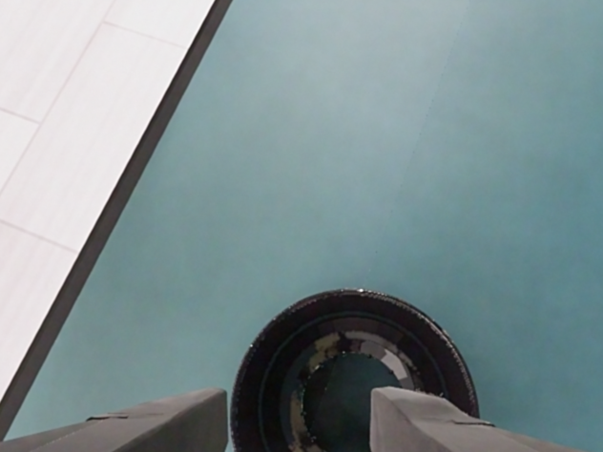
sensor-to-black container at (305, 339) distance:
198 mm
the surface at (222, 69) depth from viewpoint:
269 mm
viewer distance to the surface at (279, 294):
232 mm
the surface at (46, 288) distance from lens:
1023 mm
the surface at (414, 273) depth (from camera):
228 mm
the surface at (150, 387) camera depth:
225 mm
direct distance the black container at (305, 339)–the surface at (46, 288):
967 mm
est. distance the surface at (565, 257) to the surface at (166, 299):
178 mm
